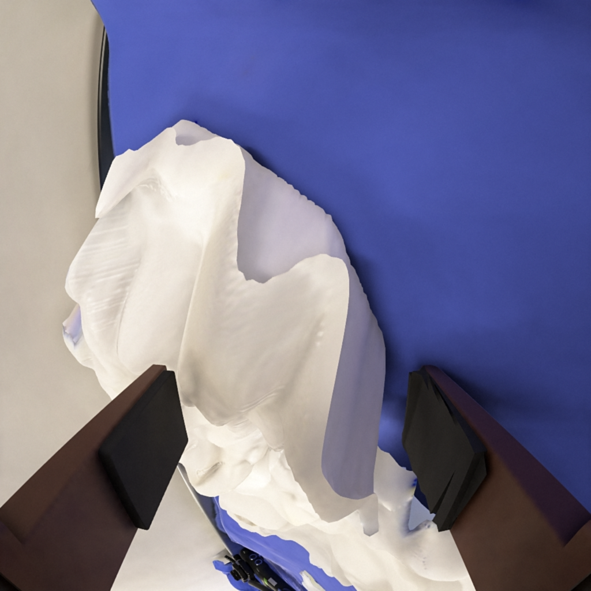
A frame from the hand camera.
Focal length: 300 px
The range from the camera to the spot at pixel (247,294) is 55 millimetres.
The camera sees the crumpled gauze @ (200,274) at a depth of 65 millimetres.
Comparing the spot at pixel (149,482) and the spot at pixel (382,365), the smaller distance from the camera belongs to the spot at pixel (149,482).
